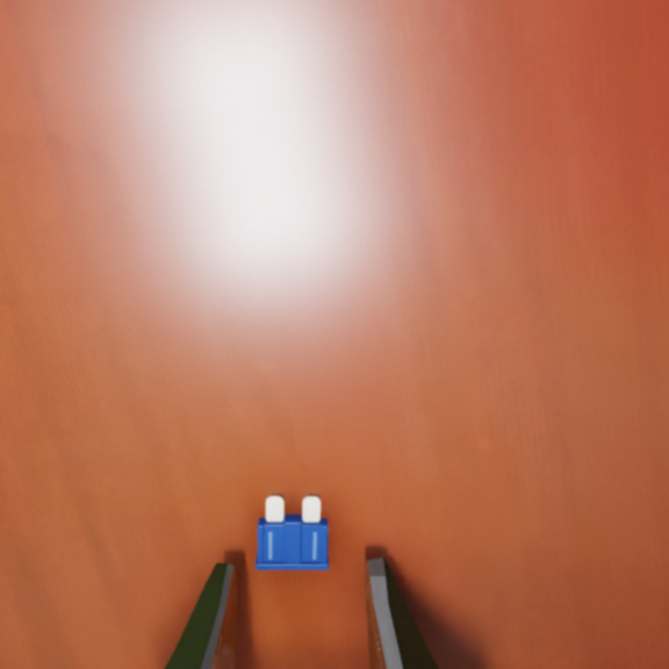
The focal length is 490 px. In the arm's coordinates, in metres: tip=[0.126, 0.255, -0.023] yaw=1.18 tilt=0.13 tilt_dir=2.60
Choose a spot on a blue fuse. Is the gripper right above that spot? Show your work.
Blue fuse: pixel (288, 533)
Spot straight below the gripper: (303, 578)
Offset right in the image: about -0.004 m
Offset up in the image: about 0.017 m
Image right, in the arm's axes = (cos(yaw), sin(yaw)) = (cos(1.18), sin(1.18)) = (0.381, 0.925)
Image up, in the arm's axes = (-sin(yaw), cos(yaw)) = (-0.925, 0.381)
Move = offset right * image right + offset up * image up = -0.004 * (0.381, 0.925) + 0.017 * (-0.925, 0.381) = (-0.017, 0.003) m
Goal = tip + move = (0.126, 0.255) + (-0.017, 0.003) = (0.109, 0.258) m
Distance to move = sqrt((-0.017)^2 + 0.003^2) = 0.017 m
Lined up (within 0.02 m)? 0.017 < 0.02, so yes
